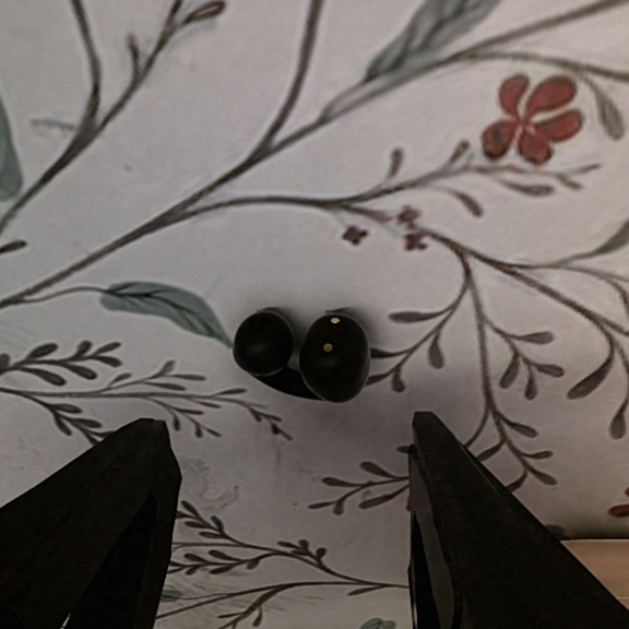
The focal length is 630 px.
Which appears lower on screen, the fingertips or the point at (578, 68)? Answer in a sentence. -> The fingertips are lower in the photo.
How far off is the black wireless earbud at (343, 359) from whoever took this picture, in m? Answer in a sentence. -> It's about 0.114 m away.
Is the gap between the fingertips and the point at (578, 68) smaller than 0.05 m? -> no
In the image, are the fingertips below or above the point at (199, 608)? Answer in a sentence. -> The fingertips appear above the point at (199, 608) in the image.
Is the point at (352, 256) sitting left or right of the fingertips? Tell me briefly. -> Right, as far as I can tell.
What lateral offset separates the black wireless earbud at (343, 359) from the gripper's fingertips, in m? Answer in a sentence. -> That's 0.009 m right.
